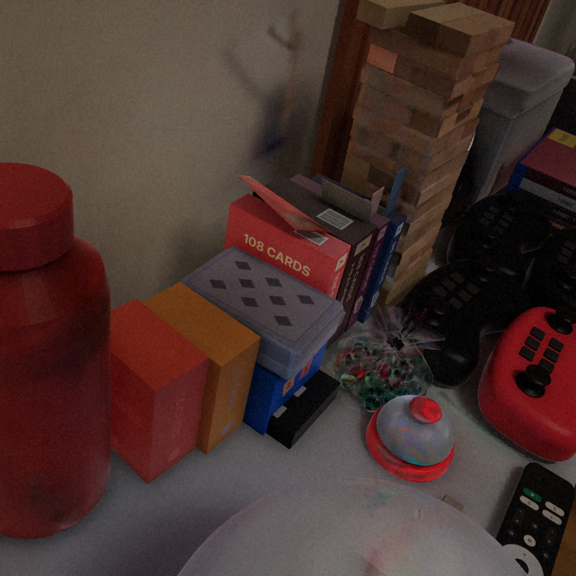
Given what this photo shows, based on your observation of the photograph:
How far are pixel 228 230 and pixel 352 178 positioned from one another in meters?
0.12

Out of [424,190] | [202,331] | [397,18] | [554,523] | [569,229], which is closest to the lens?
[202,331]

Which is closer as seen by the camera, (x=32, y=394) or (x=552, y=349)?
(x=32, y=394)

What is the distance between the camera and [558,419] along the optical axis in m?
0.43

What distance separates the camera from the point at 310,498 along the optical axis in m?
0.23

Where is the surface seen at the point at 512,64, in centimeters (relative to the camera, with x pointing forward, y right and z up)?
(66.0, 25.2, 25.1)

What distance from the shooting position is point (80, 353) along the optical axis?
26.4cm

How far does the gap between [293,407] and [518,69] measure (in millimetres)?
473

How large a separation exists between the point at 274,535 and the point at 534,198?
583 mm

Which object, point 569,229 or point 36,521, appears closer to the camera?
point 36,521

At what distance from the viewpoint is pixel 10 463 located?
0.938 ft

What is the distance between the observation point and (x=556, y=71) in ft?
2.21

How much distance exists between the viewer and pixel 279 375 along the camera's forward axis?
1.271ft

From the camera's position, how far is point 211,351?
355mm

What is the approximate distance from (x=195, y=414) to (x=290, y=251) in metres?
0.13

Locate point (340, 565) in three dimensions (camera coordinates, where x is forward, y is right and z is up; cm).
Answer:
(19.5, 1.7, -9.2)

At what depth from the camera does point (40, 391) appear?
0.26 m
